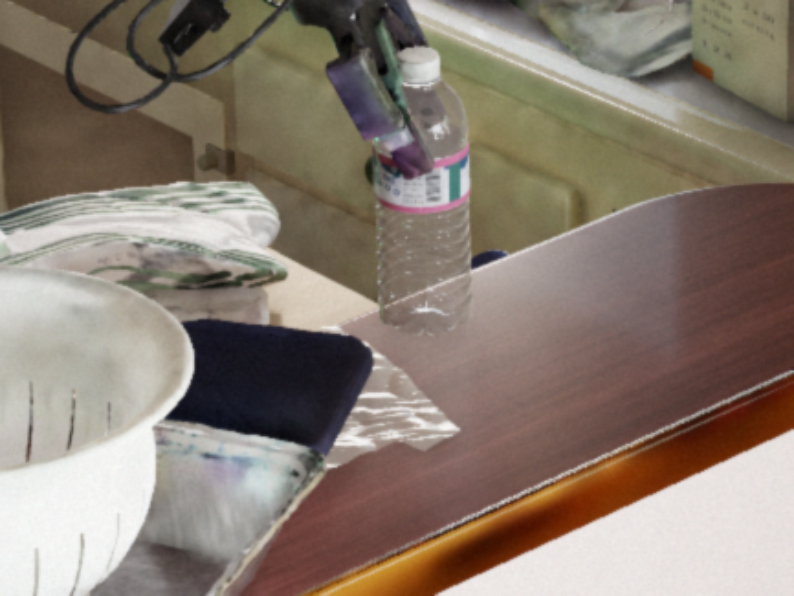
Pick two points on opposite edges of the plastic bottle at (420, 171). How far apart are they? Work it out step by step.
True size: about 17.3 cm
Edges: (419, 82), (424, 331)
Size in the image = sqrt((424 - 419)^2 + (331 - 82)^2) = 249 px
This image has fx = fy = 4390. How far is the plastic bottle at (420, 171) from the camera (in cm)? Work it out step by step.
Distance = focal length * true size / size in the image = 4390 * 17.3 / 249 = 305.0 cm
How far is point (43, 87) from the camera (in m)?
4.433
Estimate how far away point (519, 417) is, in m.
2.826
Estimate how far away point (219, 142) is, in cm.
419.5
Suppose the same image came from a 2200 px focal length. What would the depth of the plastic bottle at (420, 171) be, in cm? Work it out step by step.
Distance = focal length * true size / size in the image = 2200 * 17.3 / 249 = 152.9 cm
